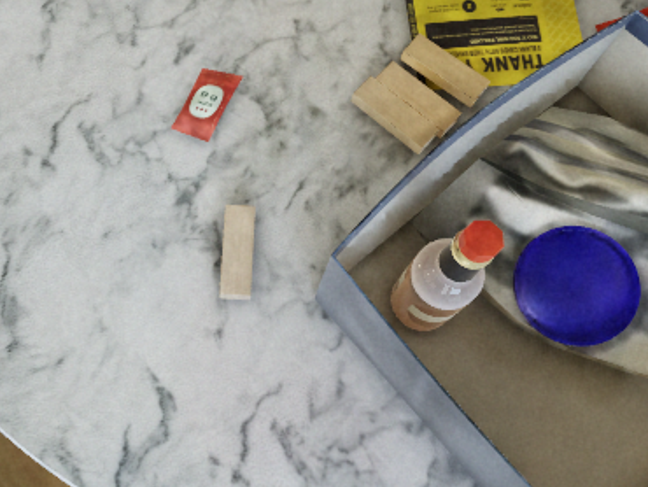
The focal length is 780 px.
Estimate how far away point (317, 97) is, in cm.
69.3
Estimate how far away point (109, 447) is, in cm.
59.0
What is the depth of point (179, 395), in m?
0.60
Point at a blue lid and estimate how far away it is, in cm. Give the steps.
Position in the image: (575, 296)
Opposite edges: (513, 286), (640, 286)
Size in the image = 640 - 513 = 127 px
Actual size ≈ 8.7 cm
Depth = focal length * actual size / size in the image = 780 * 8.7 / 127 = 53.4 cm
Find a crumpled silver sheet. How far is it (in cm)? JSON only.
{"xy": [556, 181], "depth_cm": 57.2}
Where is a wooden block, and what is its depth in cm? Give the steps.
Position in the image: (240, 289)
Opposite edges: (234, 299), (241, 205)
Size in the image = sqrt((241 - 234)^2 + (299 - 205)^2) = 94 px
Actual size ≈ 7.8 cm
Depth = focal length * actual size / size in the image = 780 * 7.8 / 94 = 64.7 cm
